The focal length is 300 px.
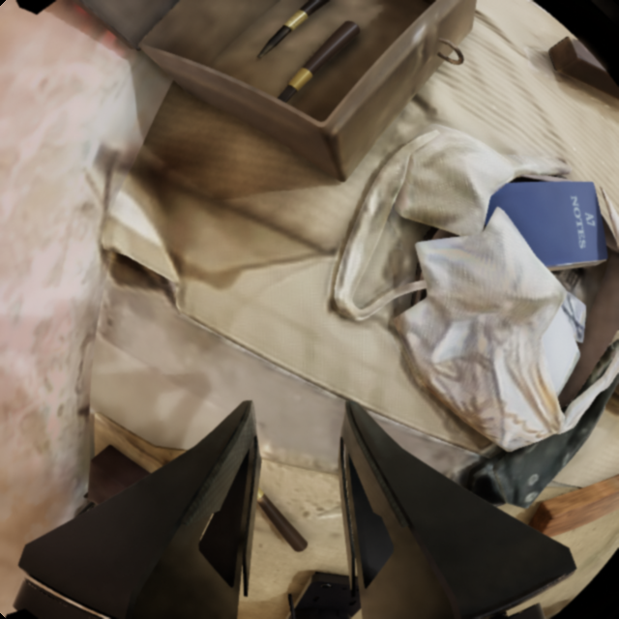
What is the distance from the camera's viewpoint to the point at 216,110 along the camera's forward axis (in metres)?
0.165

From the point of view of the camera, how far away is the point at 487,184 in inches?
5.27

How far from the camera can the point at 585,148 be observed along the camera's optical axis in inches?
5.51

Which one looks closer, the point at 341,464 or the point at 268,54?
the point at 341,464

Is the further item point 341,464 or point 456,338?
point 456,338

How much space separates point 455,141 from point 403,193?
0.046 m

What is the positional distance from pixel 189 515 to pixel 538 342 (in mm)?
171

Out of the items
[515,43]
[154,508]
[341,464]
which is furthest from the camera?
[515,43]

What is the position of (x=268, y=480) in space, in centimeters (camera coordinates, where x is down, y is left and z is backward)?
(13.2, 3.2, -20.4)

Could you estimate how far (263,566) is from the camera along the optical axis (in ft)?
0.738

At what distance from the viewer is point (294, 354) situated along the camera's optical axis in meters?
0.185

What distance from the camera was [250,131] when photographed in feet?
0.544

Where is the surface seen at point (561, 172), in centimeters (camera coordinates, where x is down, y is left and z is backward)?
(-9.3, -17.2, -13.7)

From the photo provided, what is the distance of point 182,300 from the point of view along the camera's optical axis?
0.184 meters

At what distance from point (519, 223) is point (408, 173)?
0.241 ft

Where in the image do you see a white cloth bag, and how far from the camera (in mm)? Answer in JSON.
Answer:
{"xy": [495, 346], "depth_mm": 141}

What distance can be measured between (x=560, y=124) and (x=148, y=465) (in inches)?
17.61

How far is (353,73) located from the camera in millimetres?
150
